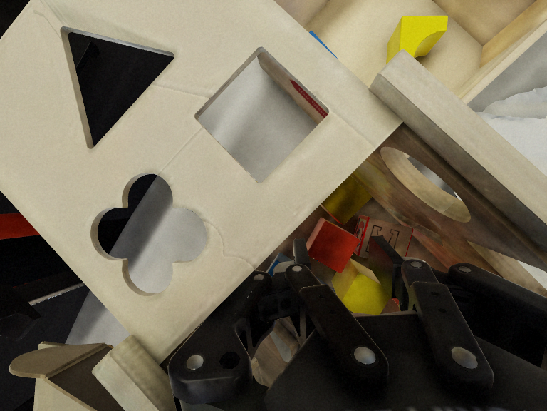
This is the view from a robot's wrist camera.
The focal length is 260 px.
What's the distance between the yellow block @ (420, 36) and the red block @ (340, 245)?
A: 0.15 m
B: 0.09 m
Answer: A
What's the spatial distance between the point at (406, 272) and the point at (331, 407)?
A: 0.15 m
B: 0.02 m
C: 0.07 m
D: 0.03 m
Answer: C
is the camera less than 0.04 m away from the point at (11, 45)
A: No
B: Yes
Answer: A
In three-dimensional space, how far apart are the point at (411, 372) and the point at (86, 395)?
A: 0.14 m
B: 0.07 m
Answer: A
